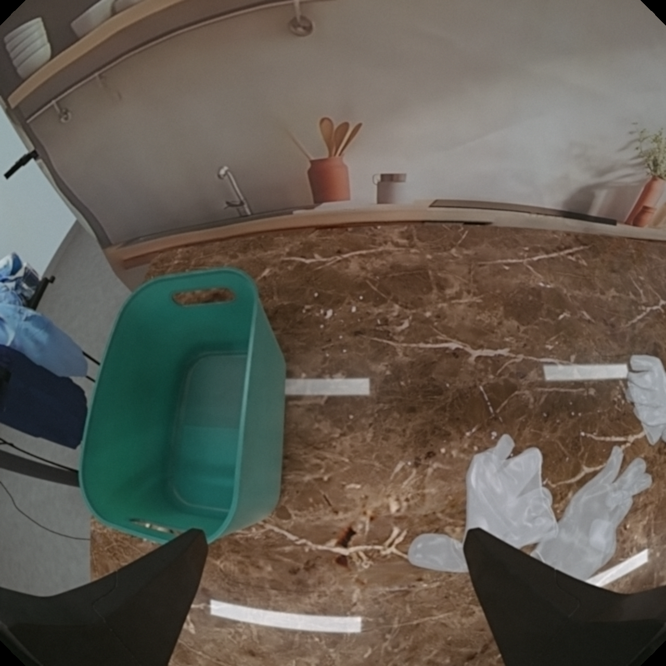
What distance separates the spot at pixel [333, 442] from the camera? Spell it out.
three hundred thirty-nine millimetres
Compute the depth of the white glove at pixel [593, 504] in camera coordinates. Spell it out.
two hundred forty-six millimetres
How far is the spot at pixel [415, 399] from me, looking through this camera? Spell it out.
three hundred fifty-four millimetres
